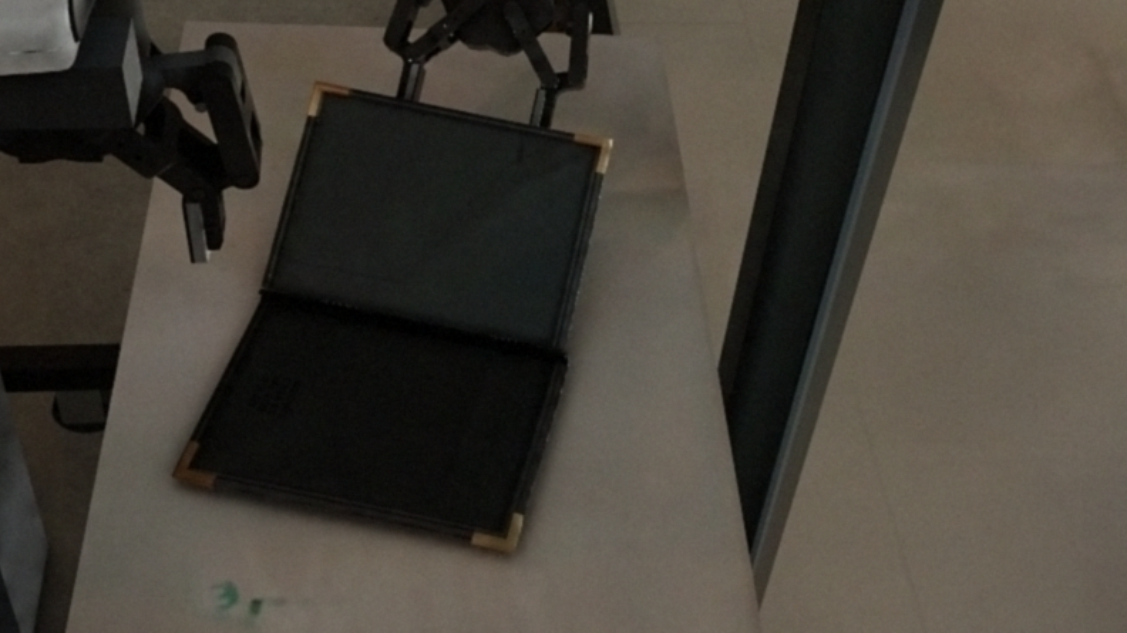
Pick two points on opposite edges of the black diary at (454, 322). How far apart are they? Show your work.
Real size ≈ 21.4 cm
Edges: (262, 281), (566, 347)
Apparent size = √((566 − 262)² + (347 − 281)²) = 311 px
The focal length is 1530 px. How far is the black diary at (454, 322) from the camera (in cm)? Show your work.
Depth = focal length × real size / apparent size = 1530 × 21.4 / 311 = 105.3 cm
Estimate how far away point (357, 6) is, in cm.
251.4
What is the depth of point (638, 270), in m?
1.103
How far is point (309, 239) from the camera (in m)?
1.056
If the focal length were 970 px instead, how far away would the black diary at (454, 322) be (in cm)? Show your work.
Depth = focal length × real size / apparent size = 970 × 21.4 / 311 = 66.7 cm
